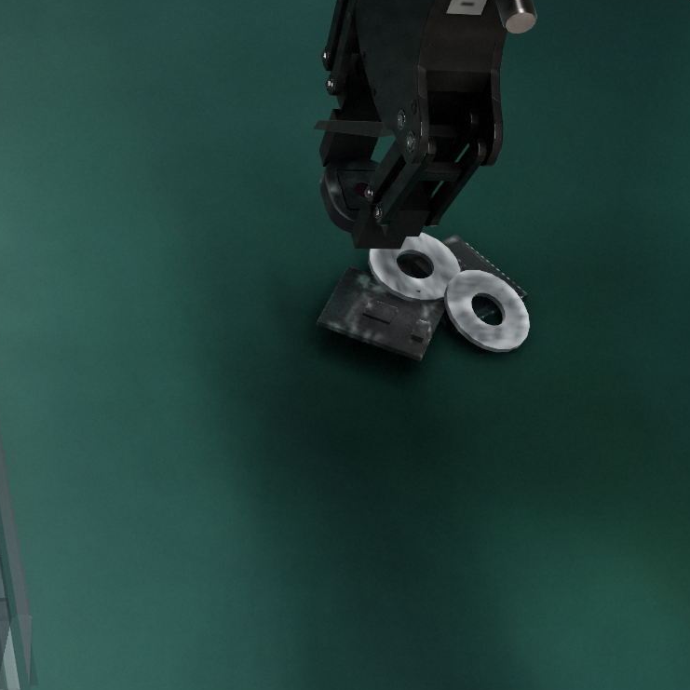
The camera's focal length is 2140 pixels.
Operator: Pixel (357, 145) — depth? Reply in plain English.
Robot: That's 67.8 centimeters.
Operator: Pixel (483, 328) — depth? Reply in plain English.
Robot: That's 75.4 centimeters.
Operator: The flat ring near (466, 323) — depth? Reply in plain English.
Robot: That's 75.2 centimeters.
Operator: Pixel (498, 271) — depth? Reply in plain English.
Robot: That's 78.5 centimeters.
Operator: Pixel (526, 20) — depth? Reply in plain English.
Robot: That's 55.2 centimeters.
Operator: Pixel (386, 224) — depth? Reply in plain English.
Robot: That's 63.5 centimeters.
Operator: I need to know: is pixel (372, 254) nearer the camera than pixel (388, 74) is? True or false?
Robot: False.
